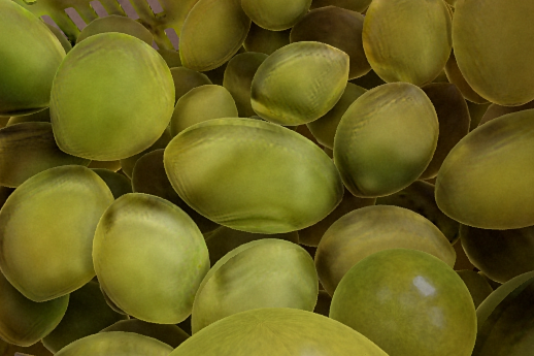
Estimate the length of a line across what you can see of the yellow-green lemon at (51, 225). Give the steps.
Actual size ≈ 6.4 cm
Opposite edges: (33, 300), (66, 165)
Apparent size = √((66 - 33)² + (300 - 165)²) = 139 px
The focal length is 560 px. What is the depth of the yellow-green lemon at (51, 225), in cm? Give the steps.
Distance = focal length × actual size / apparent size = 560 × 6.4 / 139 = 25.8 cm
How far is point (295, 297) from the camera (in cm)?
22.7
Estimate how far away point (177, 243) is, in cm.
23.6
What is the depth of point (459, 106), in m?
0.288
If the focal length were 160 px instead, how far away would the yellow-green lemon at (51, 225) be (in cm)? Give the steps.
Distance = focal length × actual size / apparent size = 160 × 6.4 / 139 = 7.4 cm
